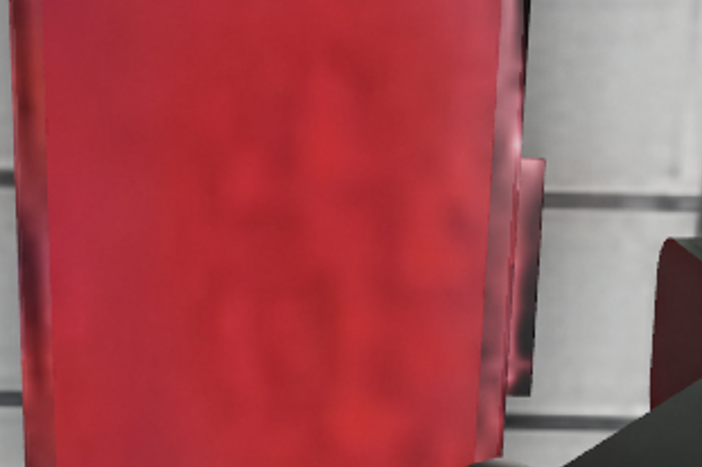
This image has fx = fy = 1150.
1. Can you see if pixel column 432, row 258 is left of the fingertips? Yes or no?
No
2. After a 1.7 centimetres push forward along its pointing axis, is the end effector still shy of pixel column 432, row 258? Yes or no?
Yes
